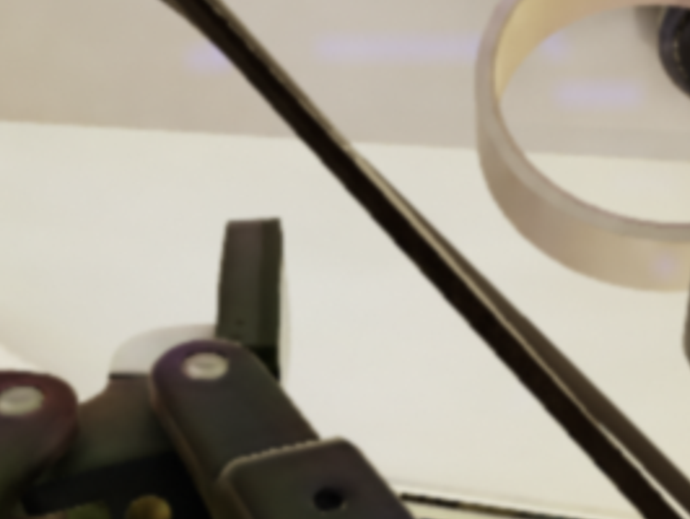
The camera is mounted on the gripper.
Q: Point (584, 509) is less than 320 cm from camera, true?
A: yes
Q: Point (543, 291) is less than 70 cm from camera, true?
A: no
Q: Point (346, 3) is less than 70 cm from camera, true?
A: yes
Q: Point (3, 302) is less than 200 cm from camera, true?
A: yes
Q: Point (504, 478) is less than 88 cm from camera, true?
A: no
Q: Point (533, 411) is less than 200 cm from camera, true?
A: yes
